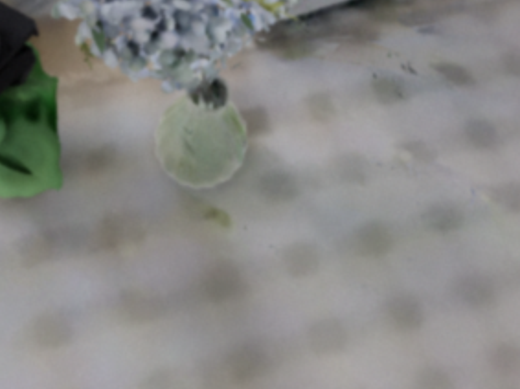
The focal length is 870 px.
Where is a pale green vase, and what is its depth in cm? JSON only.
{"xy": [197, 147], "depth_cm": 74.7}
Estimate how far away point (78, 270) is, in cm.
76.9
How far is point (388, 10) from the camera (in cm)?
95.2
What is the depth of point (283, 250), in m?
0.804
